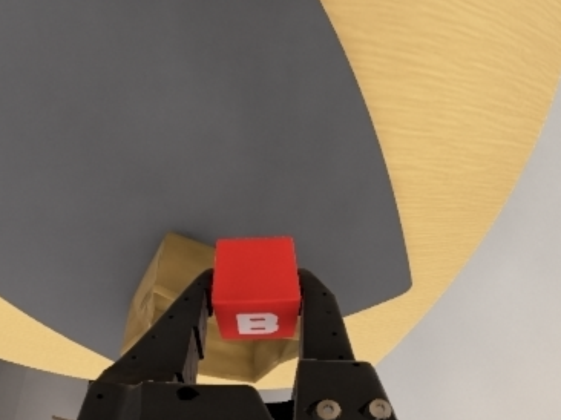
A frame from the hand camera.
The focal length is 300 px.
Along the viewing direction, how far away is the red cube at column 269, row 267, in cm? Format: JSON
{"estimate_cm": 10.4}

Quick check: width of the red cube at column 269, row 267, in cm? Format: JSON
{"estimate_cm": 2.9}

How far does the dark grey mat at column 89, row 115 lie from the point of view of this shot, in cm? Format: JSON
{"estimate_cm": 13.3}

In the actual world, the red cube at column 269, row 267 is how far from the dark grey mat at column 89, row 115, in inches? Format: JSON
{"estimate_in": 4.5}

